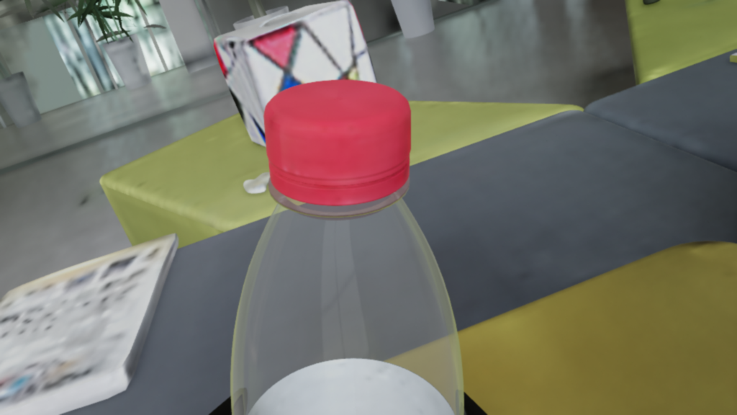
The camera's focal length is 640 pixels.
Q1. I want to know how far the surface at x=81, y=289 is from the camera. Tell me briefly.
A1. Roughly 82.2 centimeters from the viewpoint.

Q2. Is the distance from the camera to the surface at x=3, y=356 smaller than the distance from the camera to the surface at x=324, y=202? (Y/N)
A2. N

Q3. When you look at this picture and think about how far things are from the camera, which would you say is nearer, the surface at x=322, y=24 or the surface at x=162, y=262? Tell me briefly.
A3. Going with the surface at x=162, y=262.

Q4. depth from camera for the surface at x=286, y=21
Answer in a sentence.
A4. I'd say 109.4 centimeters.

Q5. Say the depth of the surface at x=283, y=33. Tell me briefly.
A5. Somewhere near 105.4 centimeters.

